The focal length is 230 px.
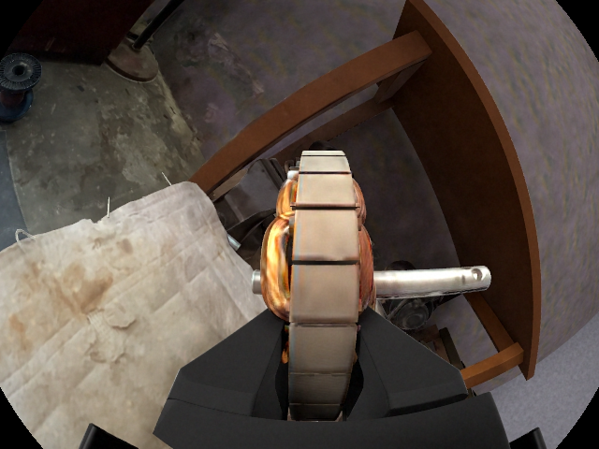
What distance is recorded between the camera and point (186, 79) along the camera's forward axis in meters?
0.88

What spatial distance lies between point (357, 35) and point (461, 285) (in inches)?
38.62

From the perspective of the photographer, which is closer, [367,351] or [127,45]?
[367,351]

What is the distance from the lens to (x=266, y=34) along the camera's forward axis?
75.9 cm

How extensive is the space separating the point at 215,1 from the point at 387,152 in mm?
1125

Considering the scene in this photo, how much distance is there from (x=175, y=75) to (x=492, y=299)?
1604 mm

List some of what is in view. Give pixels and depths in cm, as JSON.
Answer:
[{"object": "stator core", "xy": [307, 286], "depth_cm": 6.0}]

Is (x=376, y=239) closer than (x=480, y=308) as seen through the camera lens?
No

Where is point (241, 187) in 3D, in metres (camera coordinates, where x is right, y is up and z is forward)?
(-0.097, 0.062, 0.384)

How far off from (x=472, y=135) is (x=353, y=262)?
1.457ft

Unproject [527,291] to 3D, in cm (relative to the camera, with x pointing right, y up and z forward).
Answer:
(47.2, -13.9, 30.8)

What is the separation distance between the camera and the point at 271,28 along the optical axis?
2.451ft

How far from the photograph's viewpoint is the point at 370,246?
0.07m

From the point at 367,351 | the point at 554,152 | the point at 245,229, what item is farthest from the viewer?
the point at 554,152

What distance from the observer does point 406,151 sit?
2.586 feet

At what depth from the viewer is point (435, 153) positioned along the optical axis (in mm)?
581

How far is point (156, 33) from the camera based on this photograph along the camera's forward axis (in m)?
0.83

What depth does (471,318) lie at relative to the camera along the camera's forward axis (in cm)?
89.7
